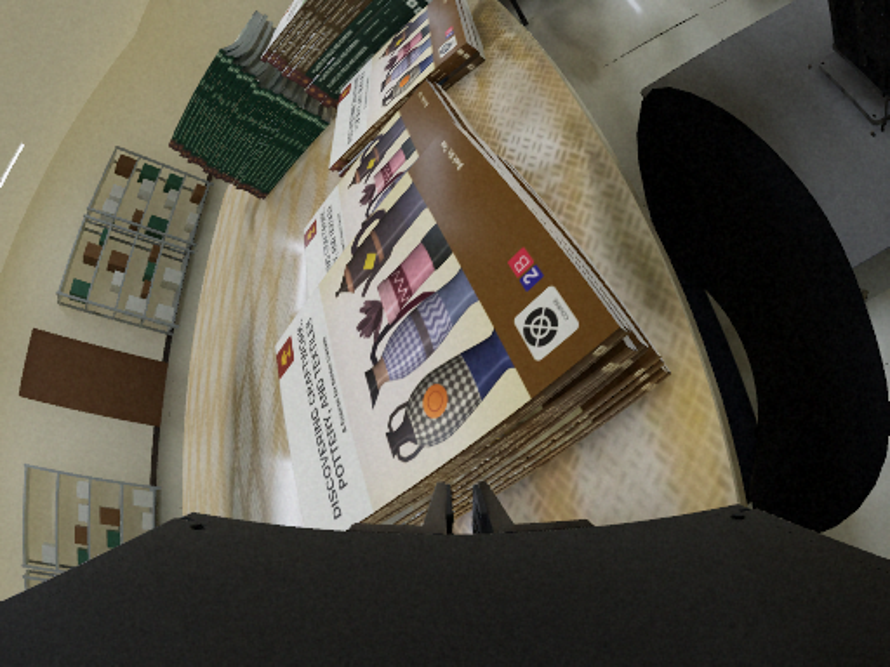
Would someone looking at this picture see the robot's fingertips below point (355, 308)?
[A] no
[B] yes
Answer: B
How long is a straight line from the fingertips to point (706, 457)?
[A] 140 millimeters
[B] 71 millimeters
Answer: A
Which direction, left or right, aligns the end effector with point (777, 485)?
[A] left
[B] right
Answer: B
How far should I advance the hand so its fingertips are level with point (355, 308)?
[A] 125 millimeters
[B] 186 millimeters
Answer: A
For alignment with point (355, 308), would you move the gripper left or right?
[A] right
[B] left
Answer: B
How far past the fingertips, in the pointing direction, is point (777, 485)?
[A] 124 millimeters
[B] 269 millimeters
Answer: A
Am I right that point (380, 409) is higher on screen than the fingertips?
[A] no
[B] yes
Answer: B
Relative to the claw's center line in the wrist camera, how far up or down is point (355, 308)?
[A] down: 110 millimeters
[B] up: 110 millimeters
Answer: B
